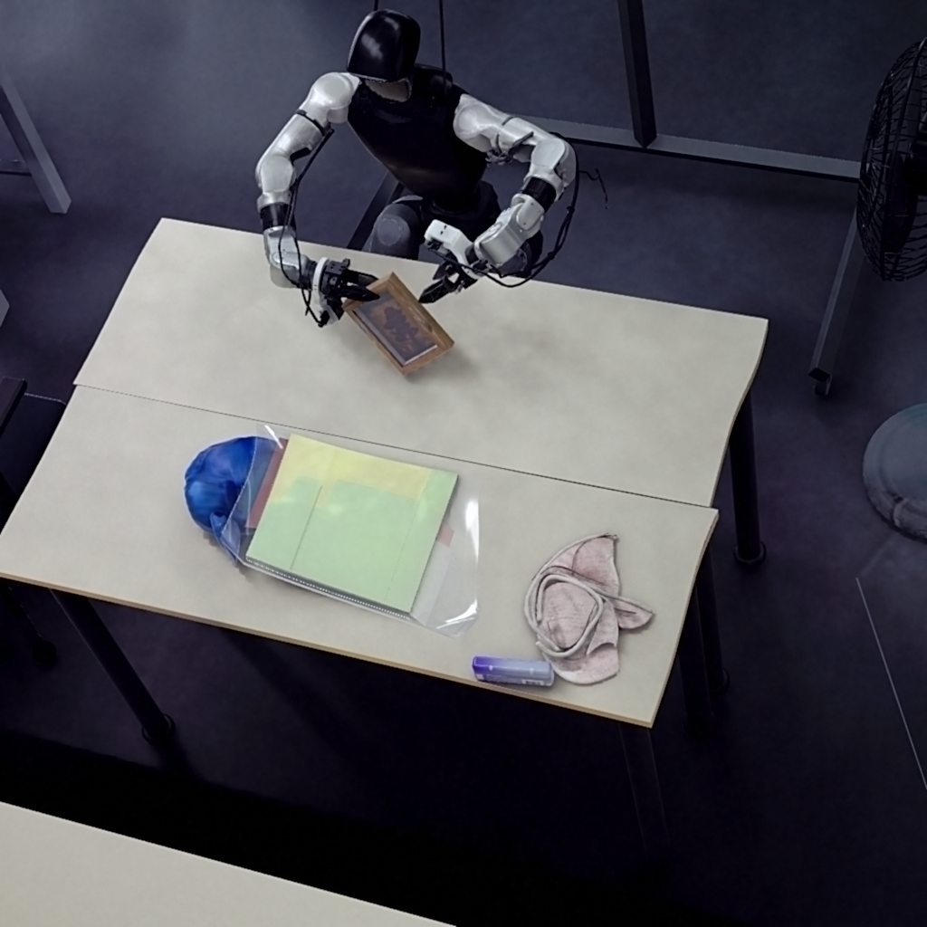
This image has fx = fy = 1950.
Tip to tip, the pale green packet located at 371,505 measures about 0.42 metres.
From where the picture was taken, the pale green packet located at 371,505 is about 3.31 metres away.
